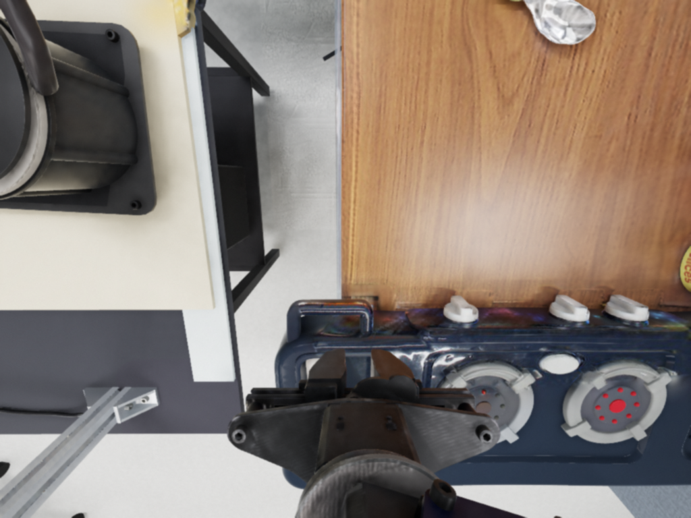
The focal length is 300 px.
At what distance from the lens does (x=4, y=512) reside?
0.19 metres

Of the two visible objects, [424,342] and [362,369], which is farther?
[362,369]

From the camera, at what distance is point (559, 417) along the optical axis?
257 millimetres

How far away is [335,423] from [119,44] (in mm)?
261

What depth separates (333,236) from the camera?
94.6 cm

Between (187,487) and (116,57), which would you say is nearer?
(116,57)

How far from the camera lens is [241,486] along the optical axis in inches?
48.52

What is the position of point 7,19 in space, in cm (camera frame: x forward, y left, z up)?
(11.9, 13.5, 9.6)

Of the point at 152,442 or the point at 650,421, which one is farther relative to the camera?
the point at 152,442

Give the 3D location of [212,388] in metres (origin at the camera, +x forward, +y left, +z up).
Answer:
(0.303, 0.135, -0.132)

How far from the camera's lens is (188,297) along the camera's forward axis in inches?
10.41

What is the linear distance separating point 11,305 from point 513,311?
44.4 centimetres

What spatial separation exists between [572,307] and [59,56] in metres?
0.38

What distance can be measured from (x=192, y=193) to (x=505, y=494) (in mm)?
1657

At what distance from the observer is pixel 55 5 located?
20.5cm

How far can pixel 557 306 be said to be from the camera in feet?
0.82

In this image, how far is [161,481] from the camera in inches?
48.16
